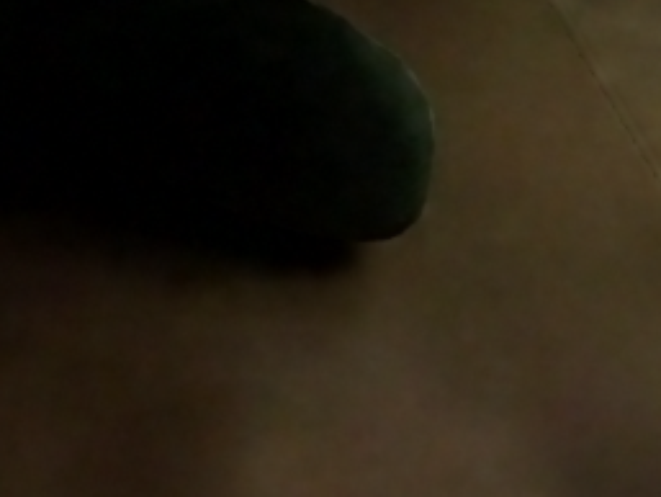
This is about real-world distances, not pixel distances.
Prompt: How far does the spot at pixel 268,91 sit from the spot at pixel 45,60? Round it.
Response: 1 inch.

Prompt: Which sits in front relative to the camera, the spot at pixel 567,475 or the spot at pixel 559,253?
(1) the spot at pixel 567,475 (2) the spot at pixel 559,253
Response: 1

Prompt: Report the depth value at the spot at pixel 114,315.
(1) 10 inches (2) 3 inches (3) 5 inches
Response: 3

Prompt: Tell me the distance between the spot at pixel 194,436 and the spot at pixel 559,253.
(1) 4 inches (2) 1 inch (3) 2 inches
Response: 3

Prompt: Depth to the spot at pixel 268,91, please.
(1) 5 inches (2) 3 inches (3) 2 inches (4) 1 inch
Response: 1

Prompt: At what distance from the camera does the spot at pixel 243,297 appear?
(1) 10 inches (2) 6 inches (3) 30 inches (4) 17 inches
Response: 2

